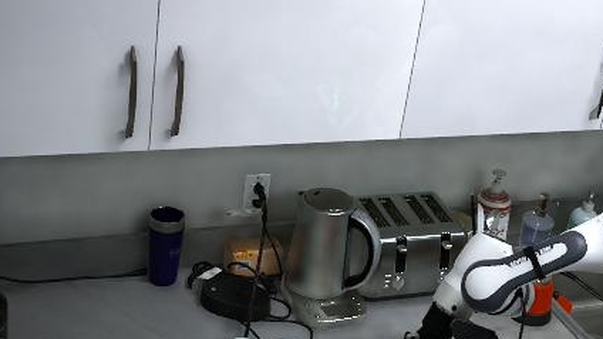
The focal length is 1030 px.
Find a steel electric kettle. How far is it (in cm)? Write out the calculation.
Location: (327, 220)
Edge pixels: (327, 298), (342, 190)
Size in the image = sqrt((342 - 327)**2 + (298 - 190)**2) = 109 px
Physical size ~ 25.2 cm
Depth = focal length * physical size / size in the image = 1030 * 25.2 / 109 = 238.1 cm
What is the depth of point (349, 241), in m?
2.374
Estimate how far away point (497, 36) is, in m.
2.141
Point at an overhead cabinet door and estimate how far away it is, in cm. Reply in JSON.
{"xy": [518, 43], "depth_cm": 217.3}
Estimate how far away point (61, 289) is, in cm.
229.5
